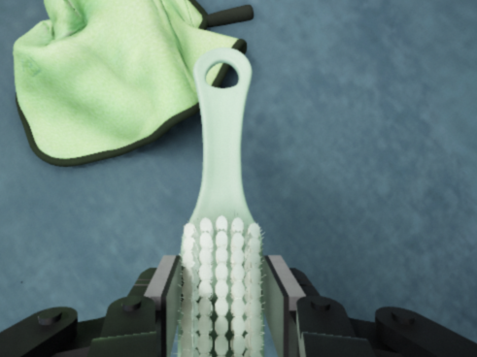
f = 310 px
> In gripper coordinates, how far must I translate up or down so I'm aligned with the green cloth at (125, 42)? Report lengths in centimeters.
For the arm to point straight at the green cloth at (125, 42), its up/down shift in the gripper's frame is 13.2 centimeters up.
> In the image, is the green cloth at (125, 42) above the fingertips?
Yes.
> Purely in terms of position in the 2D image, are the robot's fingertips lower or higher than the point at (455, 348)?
In the 2D image, the robot's fingertips appear higher than the point at (455, 348).
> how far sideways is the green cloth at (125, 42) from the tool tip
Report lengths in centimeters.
Measured sideways from the fingers, the position of the green cloth at (125, 42) is 7.0 centimeters left.
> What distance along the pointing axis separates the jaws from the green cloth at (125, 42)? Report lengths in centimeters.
In the gripper's forward direction, the gap from the tips to the green cloth at (125, 42) measures 12.1 centimeters.
